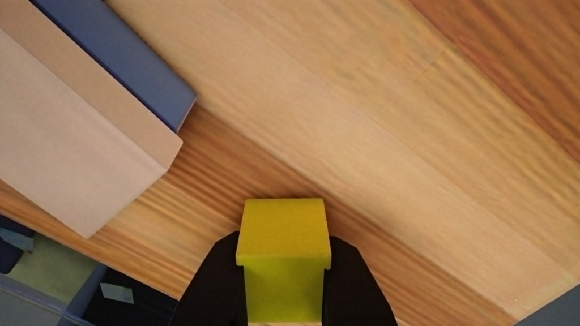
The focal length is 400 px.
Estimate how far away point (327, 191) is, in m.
0.142
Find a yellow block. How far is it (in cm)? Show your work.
Location: (296, 240)
Endpoints: (282, 198), (284, 322)
Size in pixels = √((284 - 282)² + (322 - 198)²) = 124 px
True size ≈ 4.0 cm
Depth = focal length · true size / size in pixels = 400 · 4.0 / 124 = 12.9 cm
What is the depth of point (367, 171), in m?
0.138
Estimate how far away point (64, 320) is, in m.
0.571
